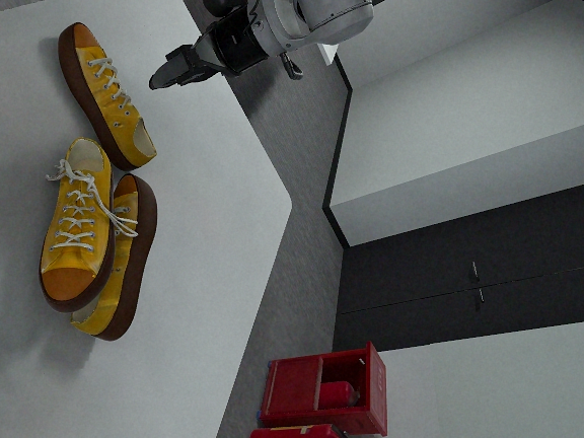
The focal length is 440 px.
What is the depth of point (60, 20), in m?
0.71
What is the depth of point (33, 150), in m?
0.59
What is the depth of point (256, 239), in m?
1.06
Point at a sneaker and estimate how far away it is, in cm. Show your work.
Location: (94, 65)
Edges: (66, 28), (139, 167)
Size in the image = sqrt((139 - 66)**2 + (167 - 28)**2) = 157 px
Actual size ~ 23.0 cm
Depth = focal length * actual size / size in the image = 440 * 23.0 / 157 = 64.5 cm
